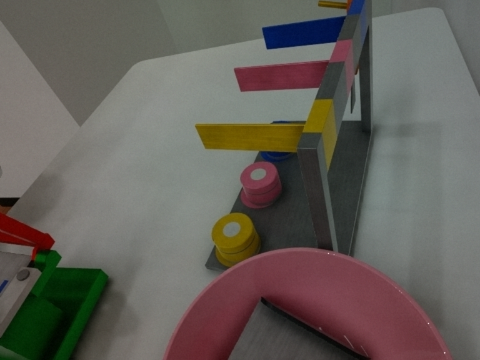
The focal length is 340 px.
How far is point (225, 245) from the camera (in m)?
0.286
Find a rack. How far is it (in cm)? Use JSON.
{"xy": [330, 210], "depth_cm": 19.9}
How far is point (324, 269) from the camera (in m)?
0.221
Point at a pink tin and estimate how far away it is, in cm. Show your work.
Location: (260, 179)
Opposite edges: (253, 163), (269, 203)
Size in pixels = √((269 - 253)² + (203 - 163)²) = 43 px
True size ≈ 4.5 cm
Depth = focal length · true size / size in pixels = 340 · 4.5 / 43 = 35.6 cm
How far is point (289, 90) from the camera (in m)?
0.495
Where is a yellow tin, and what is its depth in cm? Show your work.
Location: (236, 239)
Opposite edges: (216, 246), (254, 228)
Size in pixels = √((254 - 216)² + (246 - 228)²) = 42 px
True size ≈ 3.7 cm
Depth = focal length · true size / size in pixels = 340 · 3.7 / 42 = 30.0 cm
